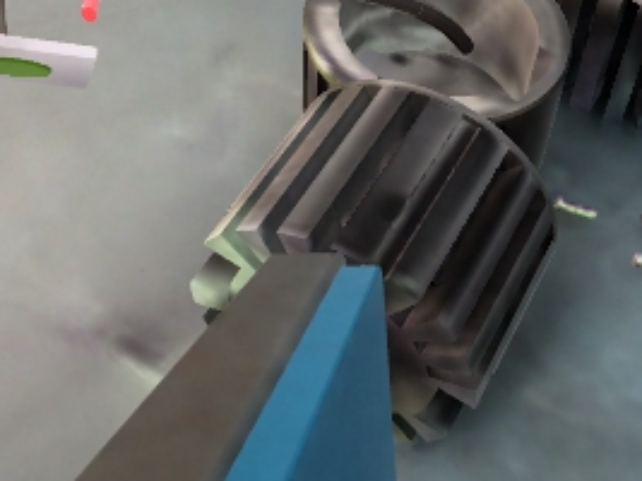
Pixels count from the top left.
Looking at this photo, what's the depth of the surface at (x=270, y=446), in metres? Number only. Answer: 0.054
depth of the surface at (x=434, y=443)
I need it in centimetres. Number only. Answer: 19.2
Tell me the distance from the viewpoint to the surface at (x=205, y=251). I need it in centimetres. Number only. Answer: 21.7
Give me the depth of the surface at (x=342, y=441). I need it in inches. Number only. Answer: 2.5
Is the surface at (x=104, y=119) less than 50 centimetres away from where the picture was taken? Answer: Yes
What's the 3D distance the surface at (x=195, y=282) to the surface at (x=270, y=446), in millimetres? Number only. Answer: 129
